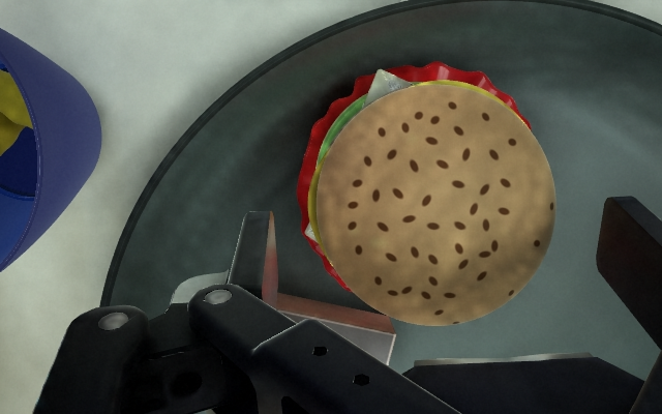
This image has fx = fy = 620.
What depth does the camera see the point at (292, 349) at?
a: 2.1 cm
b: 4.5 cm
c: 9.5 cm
c
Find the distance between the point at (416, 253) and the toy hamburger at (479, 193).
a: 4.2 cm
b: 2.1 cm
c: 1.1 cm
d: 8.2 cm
b
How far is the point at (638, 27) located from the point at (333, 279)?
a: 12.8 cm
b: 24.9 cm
a
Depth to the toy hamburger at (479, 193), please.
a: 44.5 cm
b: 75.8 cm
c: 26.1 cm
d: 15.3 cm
d
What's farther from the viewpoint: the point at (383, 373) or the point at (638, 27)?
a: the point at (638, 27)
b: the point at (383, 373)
a
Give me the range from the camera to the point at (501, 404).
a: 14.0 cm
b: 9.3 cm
b
